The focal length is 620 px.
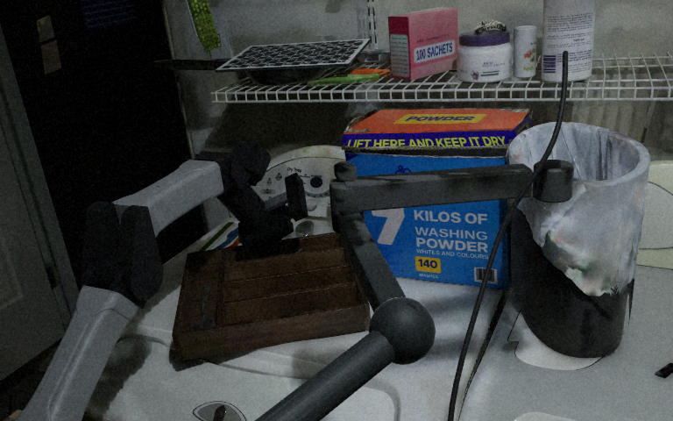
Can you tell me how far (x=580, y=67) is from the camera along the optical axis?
44.34 inches

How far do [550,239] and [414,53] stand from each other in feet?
1.957

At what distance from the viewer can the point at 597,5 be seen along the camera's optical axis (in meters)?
1.332

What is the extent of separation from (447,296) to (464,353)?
20.66 inches

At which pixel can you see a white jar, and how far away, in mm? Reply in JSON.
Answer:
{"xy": [473, 67], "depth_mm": 1186}

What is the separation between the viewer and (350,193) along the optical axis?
60.7 cm

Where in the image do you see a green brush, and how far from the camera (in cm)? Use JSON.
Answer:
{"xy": [195, 10], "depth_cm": 128.2}

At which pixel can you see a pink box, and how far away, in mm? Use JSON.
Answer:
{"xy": [428, 33], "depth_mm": 1273}

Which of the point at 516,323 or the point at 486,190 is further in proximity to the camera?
the point at 516,323

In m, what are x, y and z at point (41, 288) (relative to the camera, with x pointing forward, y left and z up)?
(2.339, 1.116, -0.297)

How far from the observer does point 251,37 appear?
5.424 ft

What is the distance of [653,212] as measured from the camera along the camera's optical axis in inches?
42.95

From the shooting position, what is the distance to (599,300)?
81.9 centimetres

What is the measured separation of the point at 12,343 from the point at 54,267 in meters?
0.318

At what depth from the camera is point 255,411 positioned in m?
0.917

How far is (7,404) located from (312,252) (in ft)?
6.186

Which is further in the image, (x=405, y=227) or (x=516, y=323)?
(x=405, y=227)

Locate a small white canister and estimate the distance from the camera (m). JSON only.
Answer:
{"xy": [521, 67], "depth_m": 1.192}

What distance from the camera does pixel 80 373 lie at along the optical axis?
0.766 metres

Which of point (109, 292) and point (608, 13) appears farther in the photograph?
point (608, 13)

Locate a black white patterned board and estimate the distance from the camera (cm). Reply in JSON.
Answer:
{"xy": [279, 60], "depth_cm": 134.5}

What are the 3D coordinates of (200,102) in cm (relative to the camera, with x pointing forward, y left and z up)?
(179.2, 39.5, 31.4)
